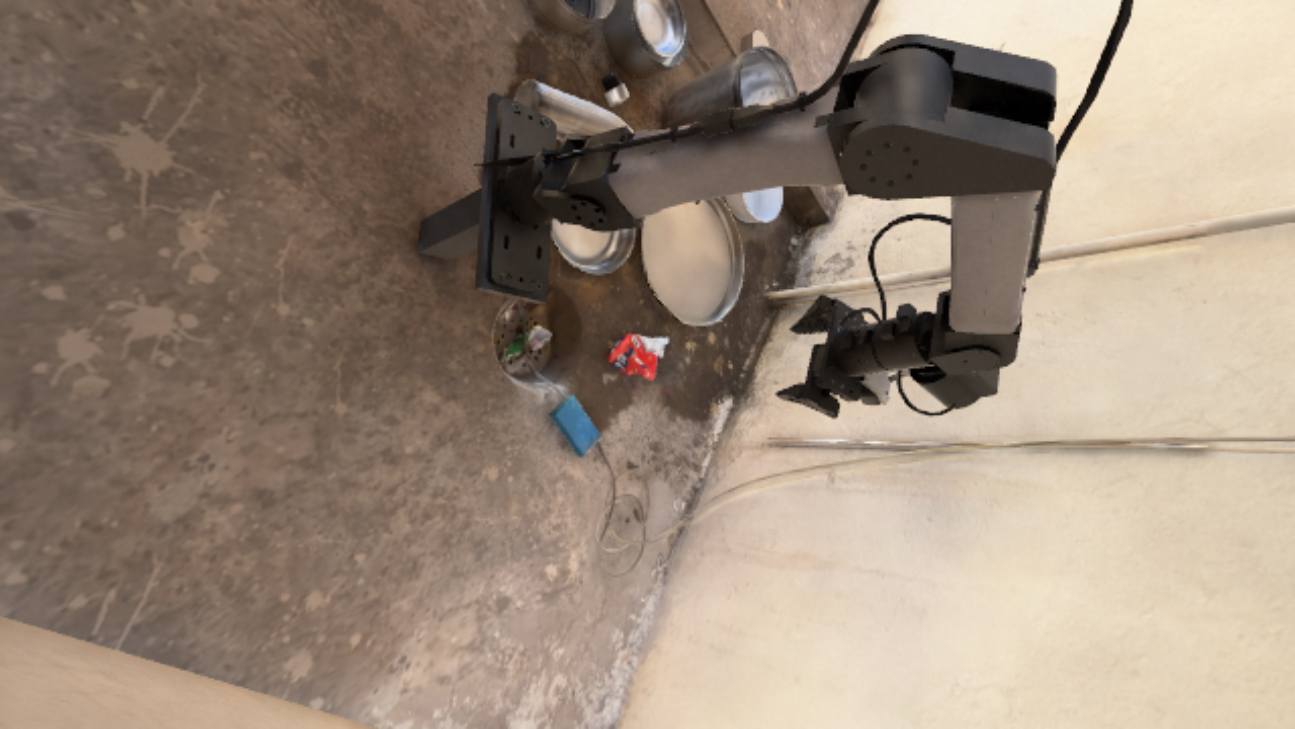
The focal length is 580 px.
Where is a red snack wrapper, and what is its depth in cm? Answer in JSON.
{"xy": [638, 349], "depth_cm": 101.6}
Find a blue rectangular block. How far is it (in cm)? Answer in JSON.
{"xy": [575, 426], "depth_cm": 89.3}
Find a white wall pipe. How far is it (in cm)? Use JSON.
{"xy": [1103, 248], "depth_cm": 86.3}
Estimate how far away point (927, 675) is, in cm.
69.1
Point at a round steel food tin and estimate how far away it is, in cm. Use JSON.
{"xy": [630, 47], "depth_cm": 94.8}
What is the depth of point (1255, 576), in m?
0.575
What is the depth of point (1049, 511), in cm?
71.9
